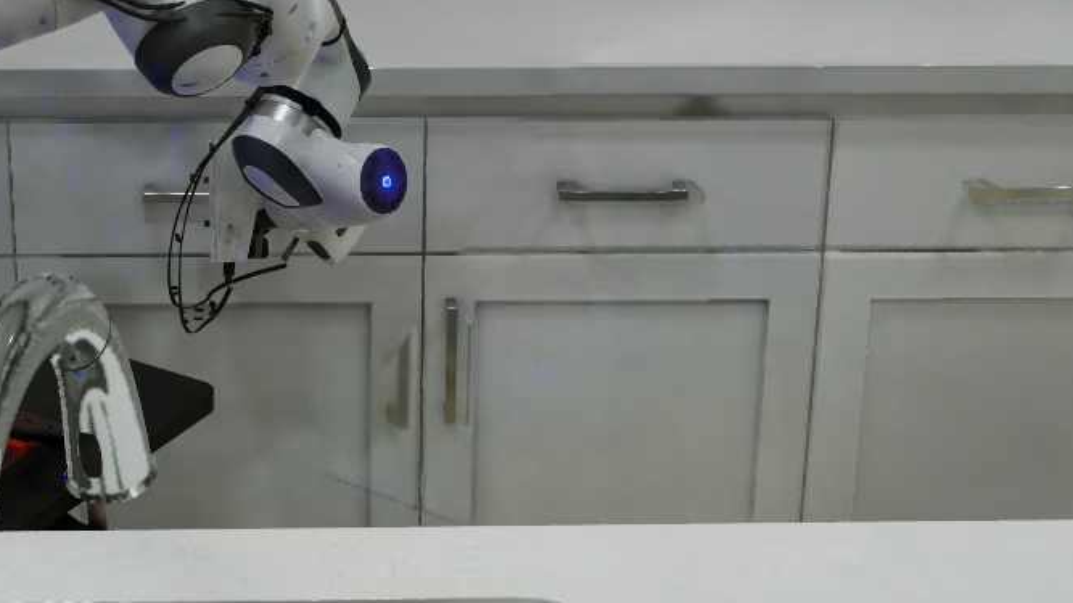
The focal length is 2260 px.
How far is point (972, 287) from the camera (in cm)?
271.1
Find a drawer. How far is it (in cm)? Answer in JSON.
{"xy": [560, 177], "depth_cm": 264.5}
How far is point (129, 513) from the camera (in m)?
2.793
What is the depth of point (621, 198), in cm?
262.2
